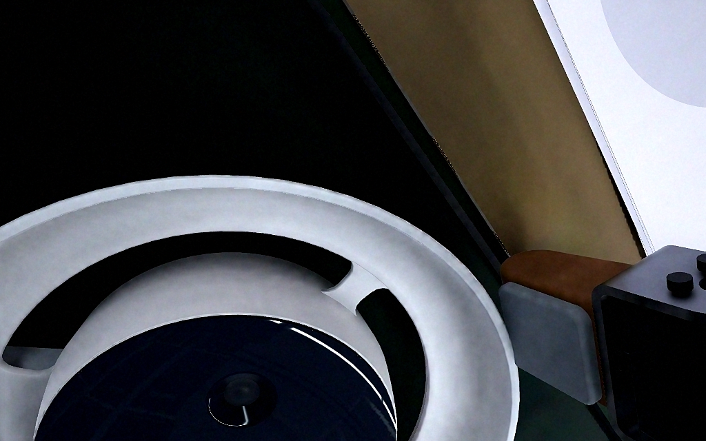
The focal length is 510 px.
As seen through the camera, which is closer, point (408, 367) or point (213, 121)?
point (213, 121)

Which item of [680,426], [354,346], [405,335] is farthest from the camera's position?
[405,335]

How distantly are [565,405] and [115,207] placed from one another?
16.4 cm

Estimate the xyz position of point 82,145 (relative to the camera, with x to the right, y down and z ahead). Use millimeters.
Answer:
(-61, -17, 115)

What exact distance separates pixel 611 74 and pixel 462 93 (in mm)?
32

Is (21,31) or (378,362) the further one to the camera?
(378,362)

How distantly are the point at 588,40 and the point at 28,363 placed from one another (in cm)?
14.7

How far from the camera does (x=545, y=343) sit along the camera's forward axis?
0.110m

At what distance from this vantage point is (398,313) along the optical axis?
5.99 inches

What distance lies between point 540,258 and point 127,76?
10.3 centimetres

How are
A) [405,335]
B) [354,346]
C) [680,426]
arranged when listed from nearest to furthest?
[680,426] → [354,346] → [405,335]

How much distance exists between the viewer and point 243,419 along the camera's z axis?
0.377ft

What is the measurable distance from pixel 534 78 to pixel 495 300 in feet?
0.234

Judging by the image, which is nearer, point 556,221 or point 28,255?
point 28,255

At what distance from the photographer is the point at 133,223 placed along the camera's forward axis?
0.355 ft

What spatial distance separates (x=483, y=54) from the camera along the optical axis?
4.31 inches

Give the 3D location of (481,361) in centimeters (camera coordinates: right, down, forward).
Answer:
(3.4, 3.8, 13.6)

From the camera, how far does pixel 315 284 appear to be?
0.419 feet

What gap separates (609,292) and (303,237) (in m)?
0.064

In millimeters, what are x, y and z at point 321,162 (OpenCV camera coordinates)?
(-8, -15, 128)

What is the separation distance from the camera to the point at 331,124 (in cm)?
12.5

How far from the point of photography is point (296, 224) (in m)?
0.116

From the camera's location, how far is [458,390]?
0.145 metres
